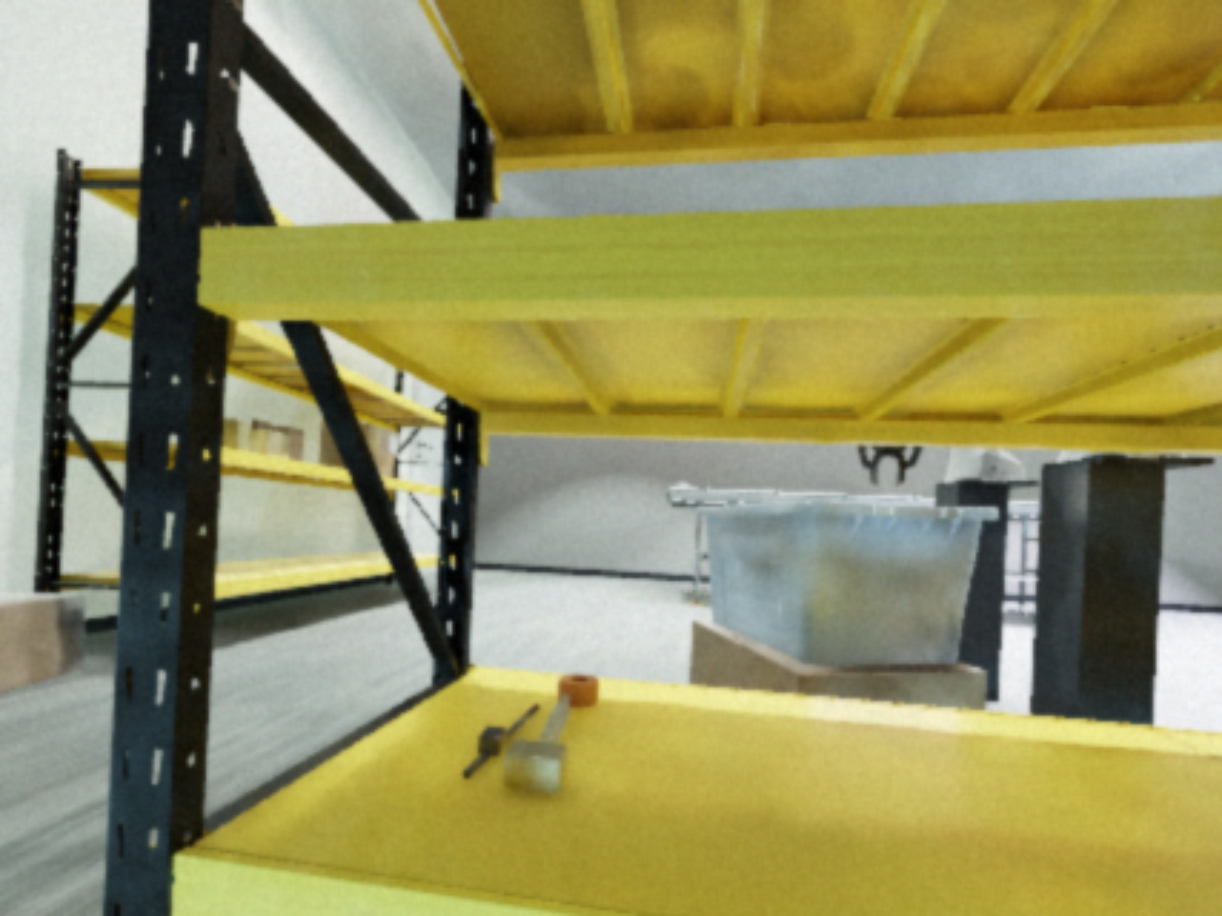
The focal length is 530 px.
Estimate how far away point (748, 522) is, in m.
1.205
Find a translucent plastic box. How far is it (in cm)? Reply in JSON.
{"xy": [917, 588], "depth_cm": 103.5}
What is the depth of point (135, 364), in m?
0.351
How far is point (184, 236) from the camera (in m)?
0.348
